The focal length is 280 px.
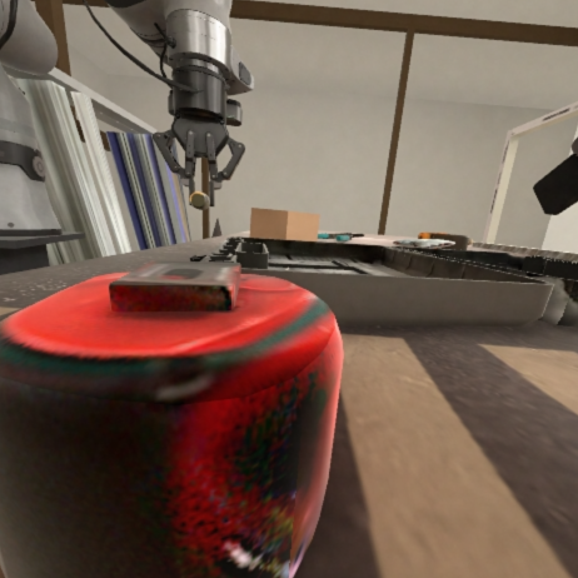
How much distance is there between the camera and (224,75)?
0.437 meters

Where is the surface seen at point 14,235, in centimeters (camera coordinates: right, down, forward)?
(-46.4, -8.9, 49.3)

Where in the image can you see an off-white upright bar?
(489, 228)

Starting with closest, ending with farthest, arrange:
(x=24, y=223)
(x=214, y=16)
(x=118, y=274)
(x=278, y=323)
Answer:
(x=278, y=323), (x=118, y=274), (x=214, y=16), (x=24, y=223)

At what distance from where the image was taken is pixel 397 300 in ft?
0.529

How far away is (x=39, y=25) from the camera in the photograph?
0.523 meters

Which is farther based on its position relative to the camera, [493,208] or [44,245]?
[493,208]

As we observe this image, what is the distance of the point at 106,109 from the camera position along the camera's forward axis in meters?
1.213

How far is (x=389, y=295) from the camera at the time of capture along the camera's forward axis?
160mm

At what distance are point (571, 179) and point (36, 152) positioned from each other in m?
0.736

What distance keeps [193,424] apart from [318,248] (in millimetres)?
392

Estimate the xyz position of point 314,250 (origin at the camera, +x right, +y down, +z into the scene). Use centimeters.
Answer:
(3.9, -5.5, 41.2)

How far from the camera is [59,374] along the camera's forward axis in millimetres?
34

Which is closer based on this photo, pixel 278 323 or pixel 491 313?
pixel 278 323

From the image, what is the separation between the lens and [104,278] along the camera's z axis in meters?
0.075

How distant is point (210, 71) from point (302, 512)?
501 millimetres

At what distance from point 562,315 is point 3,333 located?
0.271 meters

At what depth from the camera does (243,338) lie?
0.043m
